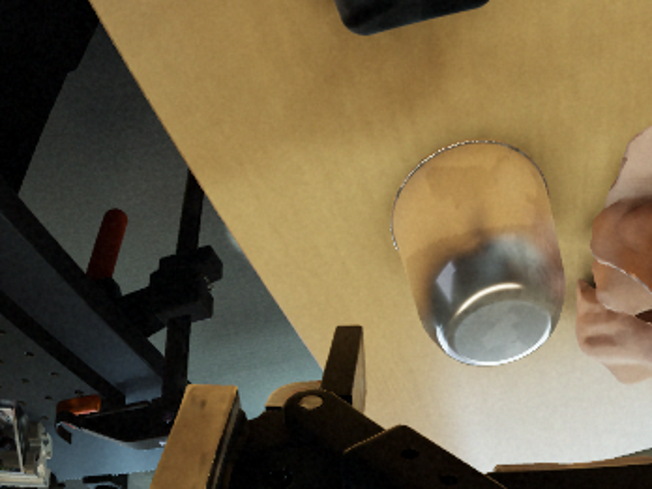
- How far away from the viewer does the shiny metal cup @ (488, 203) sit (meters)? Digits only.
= 0.217
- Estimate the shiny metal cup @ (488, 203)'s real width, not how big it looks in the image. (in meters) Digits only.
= 0.062
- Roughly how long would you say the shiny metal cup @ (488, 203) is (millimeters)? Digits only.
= 96
